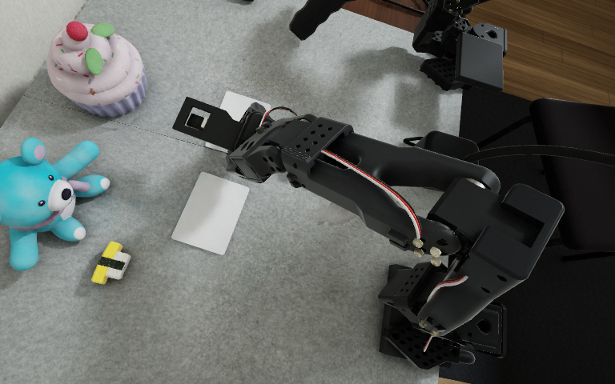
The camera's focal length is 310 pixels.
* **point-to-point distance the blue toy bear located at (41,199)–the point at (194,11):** 33 cm
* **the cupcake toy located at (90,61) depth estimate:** 32 cm
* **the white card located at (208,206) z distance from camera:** 37 cm
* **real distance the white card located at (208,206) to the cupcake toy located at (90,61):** 19 cm
